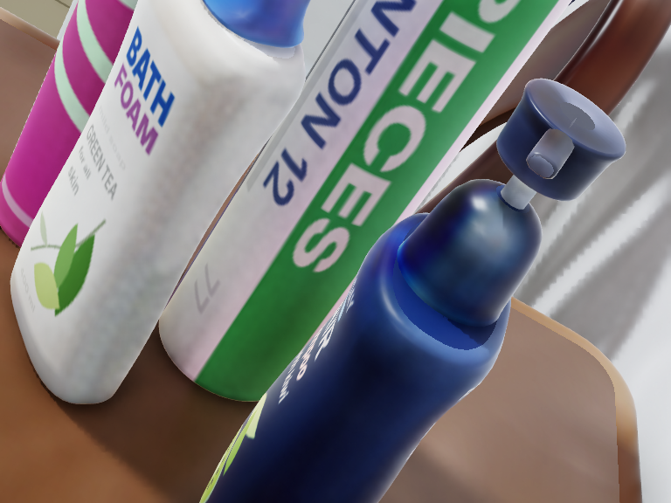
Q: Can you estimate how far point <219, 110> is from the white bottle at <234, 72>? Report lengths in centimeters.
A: 1.6
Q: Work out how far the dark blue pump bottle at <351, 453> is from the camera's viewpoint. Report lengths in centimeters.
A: 36.6
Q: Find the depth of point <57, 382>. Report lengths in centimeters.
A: 48.2
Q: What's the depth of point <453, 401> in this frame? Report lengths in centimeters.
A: 35.3
